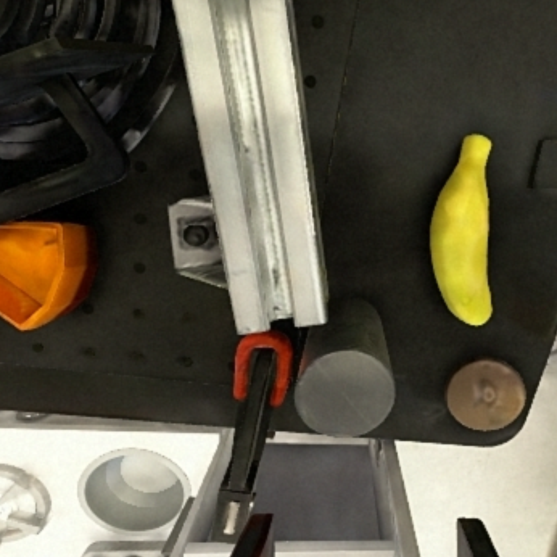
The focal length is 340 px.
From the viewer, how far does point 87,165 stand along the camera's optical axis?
159 mm

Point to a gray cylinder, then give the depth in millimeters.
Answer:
[345, 387], 147 millimeters

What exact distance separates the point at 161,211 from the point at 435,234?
140 mm

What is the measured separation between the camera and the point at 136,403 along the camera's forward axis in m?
0.249

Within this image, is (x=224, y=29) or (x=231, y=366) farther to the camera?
(x=231, y=366)

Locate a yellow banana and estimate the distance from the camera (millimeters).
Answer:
(454,259), 155 millimeters

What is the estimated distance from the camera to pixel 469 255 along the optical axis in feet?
0.499

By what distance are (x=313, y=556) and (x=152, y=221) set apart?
41.8 cm

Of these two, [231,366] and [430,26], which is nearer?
[430,26]

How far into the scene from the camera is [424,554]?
117.9cm

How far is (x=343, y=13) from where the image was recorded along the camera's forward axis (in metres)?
0.147

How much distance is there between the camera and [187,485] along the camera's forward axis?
0.614 metres

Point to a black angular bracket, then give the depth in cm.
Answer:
(36, 66), 12.2 cm

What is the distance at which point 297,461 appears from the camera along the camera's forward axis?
62.9 cm

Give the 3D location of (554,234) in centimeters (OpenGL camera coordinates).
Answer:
(16.6, 2.7, -16.5)

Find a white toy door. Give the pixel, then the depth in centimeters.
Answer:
(409,546), 16.5 centimeters

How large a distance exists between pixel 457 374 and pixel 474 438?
0.190ft

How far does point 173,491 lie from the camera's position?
677mm

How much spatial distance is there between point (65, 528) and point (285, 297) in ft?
2.290

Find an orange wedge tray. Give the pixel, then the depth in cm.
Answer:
(4,269), 21.0 cm

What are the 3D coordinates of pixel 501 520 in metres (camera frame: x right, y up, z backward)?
(0.796, -0.842, -1.089)
